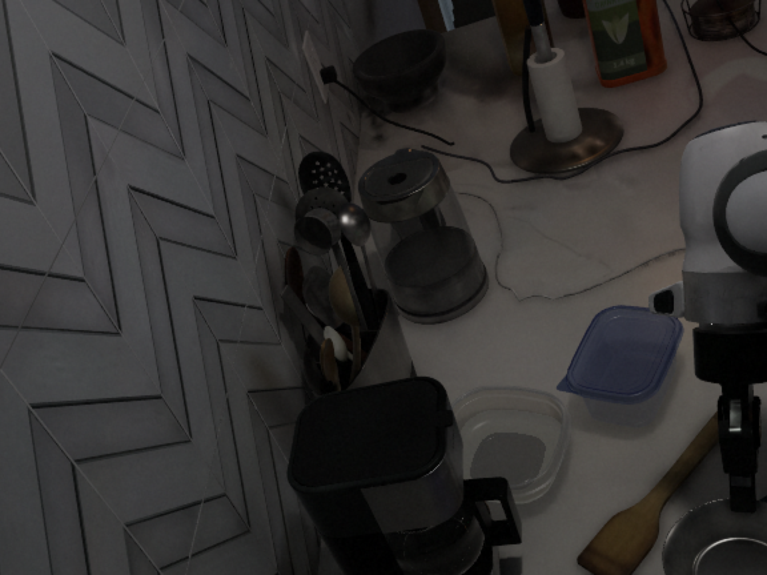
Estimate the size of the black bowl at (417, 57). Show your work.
Physical size ≈ 18.7 cm
Edge pixels: (365, 91), (445, 51)
Size in the image = √((445 − 365)² + (91 − 51)²) = 89 px
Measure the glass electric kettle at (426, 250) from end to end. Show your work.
Physical size ≈ 25.2 cm
Edge pixels: (392, 154), (448, 309)
Size in the image = √((448 − 392)² + (309 − 154)²) = 165 px
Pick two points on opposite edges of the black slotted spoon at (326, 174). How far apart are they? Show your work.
Physical size ≈ 7.2 cm
Edge pixels: (298, 170), (347, 178)
Size in the image = √((347 − 298)² + (178 − 170)²) = 50 px
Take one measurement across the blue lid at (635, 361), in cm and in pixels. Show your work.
Physical size ≈ 12.0 cm
Edge pixels: (582, 338), (665, 375)
Size in the image = √((665 − 582)² + (375 − 338)²) = 91 px
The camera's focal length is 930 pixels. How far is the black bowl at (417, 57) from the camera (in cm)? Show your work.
Distance from the camera = focal length × physical size ÷ size in the image = 930 × 18.7 ÷ 89 = 195.4 cm
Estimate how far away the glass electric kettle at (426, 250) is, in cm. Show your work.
Distance from the camera = focal length × physical size ÷ size in the image = 930 × 25.2 ÷ 165 = 142.0 cm
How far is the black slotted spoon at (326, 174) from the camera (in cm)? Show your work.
Distance from the camera = focal length × physical size ÷ size in the image = 930 × 7.2 ÷ 50 = 133.9 cm
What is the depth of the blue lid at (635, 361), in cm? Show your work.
Distance from the camera = focal length × physical size ÷ size in the image = 930 × 12.0 ÷ 91 = 122.6 cm
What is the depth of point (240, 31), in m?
1.38
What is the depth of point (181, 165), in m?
1.05
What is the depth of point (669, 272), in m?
1.36
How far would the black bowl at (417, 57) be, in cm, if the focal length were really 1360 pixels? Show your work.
Distance from the camera = focal length × physical size ÷ size in the image = 1360 × 18.7 ÷ 89 = 285.8 cm
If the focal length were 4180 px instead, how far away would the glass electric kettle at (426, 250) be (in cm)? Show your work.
Distance from the camera = focal length × physical size ÷ size in the image = 4180 × 25.2 ÷ 165 = 638.4 cm
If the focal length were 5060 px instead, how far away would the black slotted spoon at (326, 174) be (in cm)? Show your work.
Distance from the camera = focal length × physical size ÷ size in the image = 5060 × 7.2 ÷ 50 = 728.6 cm
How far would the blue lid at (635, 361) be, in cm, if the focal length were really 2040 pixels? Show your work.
Distance from the camera = focal length × physical size ÷ size in the image = 2040 × 12.0 ÷ 91 = 269.0 cm
